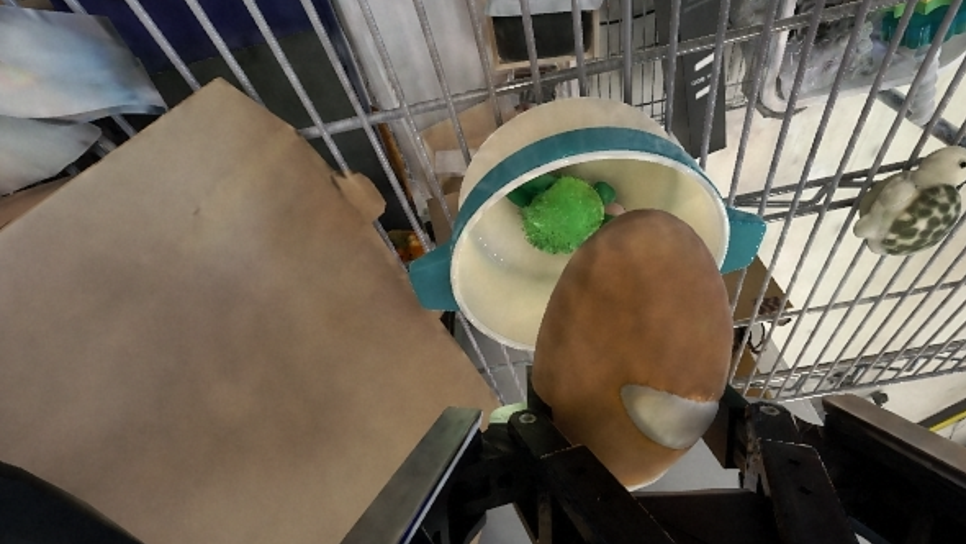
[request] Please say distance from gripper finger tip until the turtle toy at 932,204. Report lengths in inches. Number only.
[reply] 8.1
